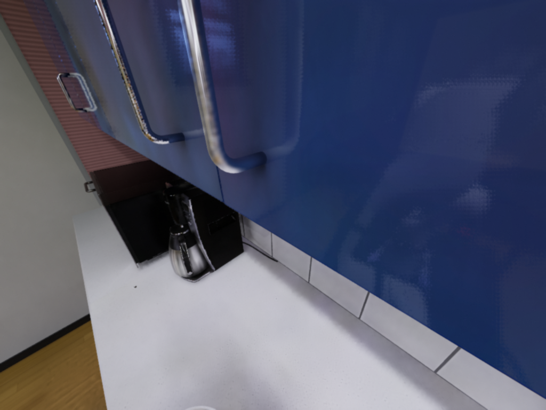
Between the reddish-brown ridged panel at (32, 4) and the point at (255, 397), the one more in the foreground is the point at (255, 397).
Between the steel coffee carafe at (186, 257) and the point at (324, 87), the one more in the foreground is the point at (324, 87).
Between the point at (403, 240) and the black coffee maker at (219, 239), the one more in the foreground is the point at (403, 240).
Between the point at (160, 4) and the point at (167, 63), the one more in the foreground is the point at (160, 4).
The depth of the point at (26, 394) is 1.135 m.
